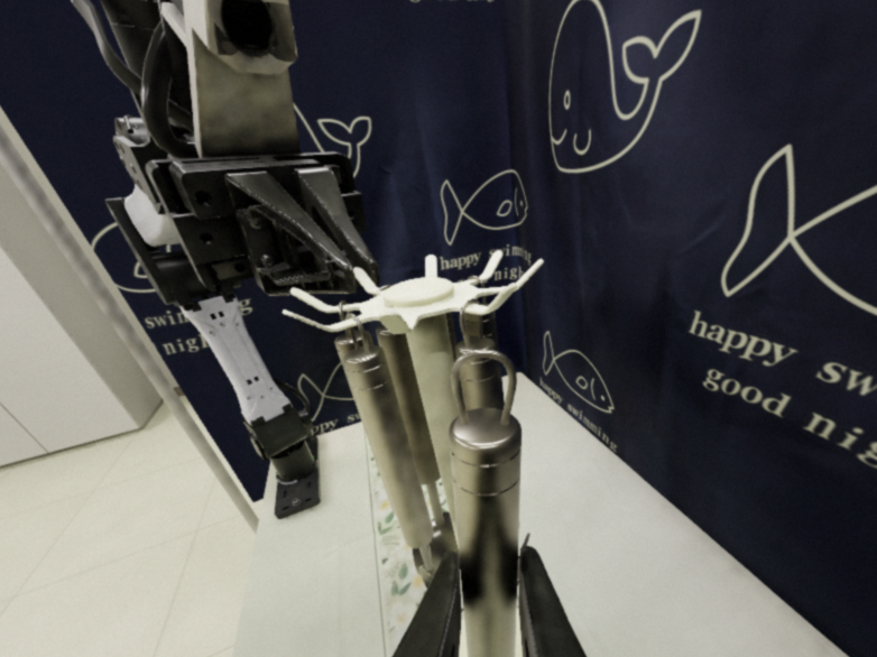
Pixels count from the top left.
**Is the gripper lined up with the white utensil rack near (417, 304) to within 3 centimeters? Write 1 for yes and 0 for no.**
0

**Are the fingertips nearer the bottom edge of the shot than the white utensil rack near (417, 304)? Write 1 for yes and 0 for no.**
1

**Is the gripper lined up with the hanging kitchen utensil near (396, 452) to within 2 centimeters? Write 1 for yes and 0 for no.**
0

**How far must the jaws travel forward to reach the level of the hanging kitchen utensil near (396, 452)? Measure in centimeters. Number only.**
5.2

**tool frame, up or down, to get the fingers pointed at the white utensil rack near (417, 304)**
up

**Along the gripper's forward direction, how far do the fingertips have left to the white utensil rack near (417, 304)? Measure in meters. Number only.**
0.062

